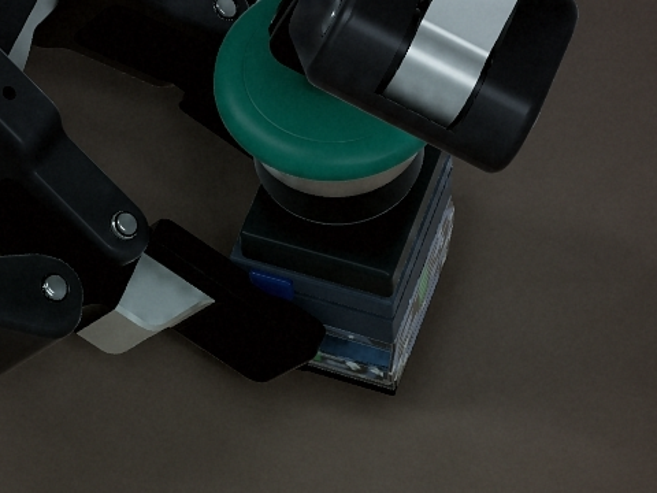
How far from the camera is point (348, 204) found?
413 mm

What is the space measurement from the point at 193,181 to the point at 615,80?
8.8cm

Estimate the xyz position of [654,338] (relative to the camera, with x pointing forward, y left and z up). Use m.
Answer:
(0.467, -0.062, -0.017)

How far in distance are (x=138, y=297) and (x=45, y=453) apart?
4.6 centimetres

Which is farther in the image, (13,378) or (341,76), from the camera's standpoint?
(13,378)

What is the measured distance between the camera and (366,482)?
45.1cm

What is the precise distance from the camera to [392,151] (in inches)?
15.61

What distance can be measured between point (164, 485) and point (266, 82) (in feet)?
0.289

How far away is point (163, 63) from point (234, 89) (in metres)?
0.061

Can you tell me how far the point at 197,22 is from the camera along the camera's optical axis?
0.447 metres

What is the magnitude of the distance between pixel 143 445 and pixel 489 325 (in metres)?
0.070

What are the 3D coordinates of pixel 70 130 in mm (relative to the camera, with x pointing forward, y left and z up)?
(496, 52, 23)

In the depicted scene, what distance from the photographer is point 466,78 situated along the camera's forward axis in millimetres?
294

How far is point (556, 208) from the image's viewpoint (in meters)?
0.483

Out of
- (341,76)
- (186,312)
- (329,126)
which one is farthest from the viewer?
(186,312)

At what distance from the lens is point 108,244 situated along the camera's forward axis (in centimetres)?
42.1

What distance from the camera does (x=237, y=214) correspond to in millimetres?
484

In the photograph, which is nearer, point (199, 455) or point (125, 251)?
point (125, 251)

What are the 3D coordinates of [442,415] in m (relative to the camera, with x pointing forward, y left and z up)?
(0.459, -0.021, -0.031)

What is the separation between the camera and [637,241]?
47.9cm

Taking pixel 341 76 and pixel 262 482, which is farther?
pixel 262 482

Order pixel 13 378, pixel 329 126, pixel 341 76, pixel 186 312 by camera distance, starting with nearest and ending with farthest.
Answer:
pixel 341 76
pixel 329 126
pixel 186 312
pixel 13 378

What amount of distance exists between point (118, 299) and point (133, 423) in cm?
4.2
